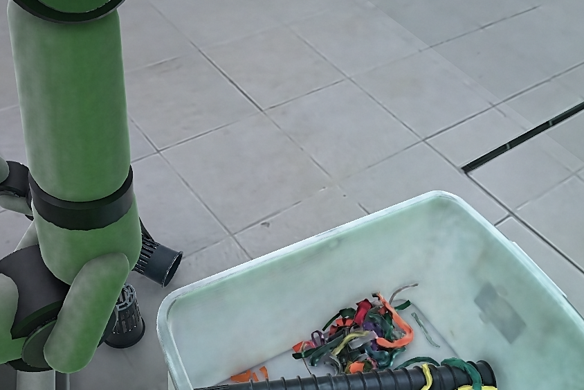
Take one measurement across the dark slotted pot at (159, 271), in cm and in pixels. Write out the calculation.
Physical size ≈ 6.7 cm
Edge pixels: (150, 279), (162, 245)
Size in pixels = sqrt((162 - 150)^2 + (279 - 245)^2) = 36 px
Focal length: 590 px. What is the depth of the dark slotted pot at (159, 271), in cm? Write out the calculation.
Distance = focal length * physical size / size in pixels = 590 * 6.7 / 36 = 109.8 cm
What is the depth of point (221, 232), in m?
1.250
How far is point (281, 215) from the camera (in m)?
1.304
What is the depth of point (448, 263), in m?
1.036
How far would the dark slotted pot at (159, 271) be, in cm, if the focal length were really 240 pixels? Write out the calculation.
Distance = focal length * physical size / size in pixels = 240 * 6.7 / 36 = 44.7 cm
